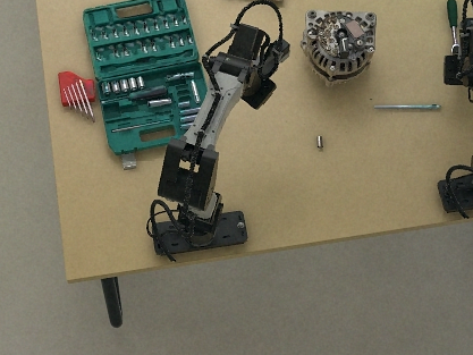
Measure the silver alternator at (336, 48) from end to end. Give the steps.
Actual size ≈ 17.6 cm
Edge pixels: (301, 48), (375, 50)
Apparent size = sqrt((375 - 301)^2 + (50 - 48)^2) = 74 px
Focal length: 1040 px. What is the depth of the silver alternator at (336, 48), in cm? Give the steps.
Distance from the camera = focal length * actual size / apparent size = 1040 * 17.6 / 74 = 247.4 cm
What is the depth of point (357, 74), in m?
2.32
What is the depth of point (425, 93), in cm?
236.4
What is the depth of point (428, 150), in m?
2.30
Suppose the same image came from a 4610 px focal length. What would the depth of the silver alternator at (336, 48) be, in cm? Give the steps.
Distance from the camera = focal length * actual size / apparent size = 4610 * 17.6 / 74 = 1096.4 cm
